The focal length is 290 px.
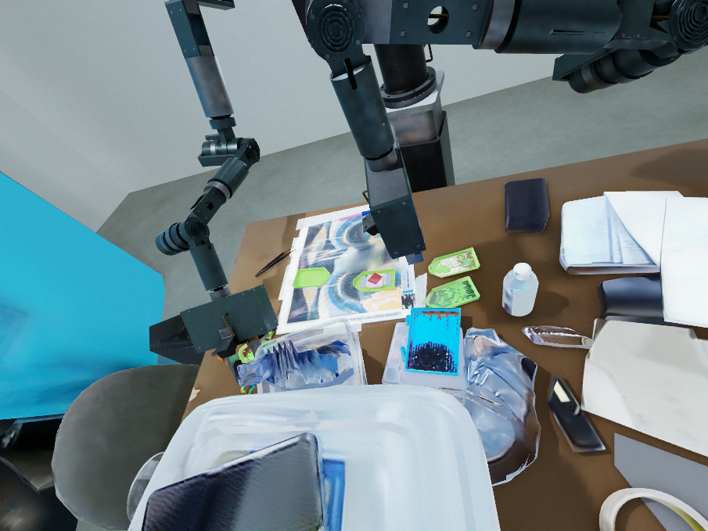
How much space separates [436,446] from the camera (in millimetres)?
228

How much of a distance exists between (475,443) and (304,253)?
58.5cm

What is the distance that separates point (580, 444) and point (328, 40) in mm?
497

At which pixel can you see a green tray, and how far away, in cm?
[447,298], 51.8 cm

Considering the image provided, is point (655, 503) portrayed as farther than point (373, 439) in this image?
Yes

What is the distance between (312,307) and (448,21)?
50.6cm

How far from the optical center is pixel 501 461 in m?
0.32

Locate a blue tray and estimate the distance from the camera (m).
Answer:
(426, 335), 0.469 m

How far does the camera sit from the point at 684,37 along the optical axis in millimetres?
271

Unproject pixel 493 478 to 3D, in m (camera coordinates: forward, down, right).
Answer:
(0.313, 0.244, 0.160)

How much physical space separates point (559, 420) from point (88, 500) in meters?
0.89

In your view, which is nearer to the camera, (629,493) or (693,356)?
(629,493)

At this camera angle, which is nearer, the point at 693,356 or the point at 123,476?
the point at 693,356

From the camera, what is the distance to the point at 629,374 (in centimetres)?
35.0

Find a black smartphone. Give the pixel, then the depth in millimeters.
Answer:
[196,528], 257 millimeters

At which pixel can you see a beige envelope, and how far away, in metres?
(663, 403), 0.321 metres

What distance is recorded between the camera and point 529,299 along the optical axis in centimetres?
41.0

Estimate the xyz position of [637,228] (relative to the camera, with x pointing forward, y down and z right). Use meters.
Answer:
(0.439, -0.056, 0.448)

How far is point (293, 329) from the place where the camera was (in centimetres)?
61.1

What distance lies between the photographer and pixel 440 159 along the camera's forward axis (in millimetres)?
758

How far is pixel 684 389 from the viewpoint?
0.32 m
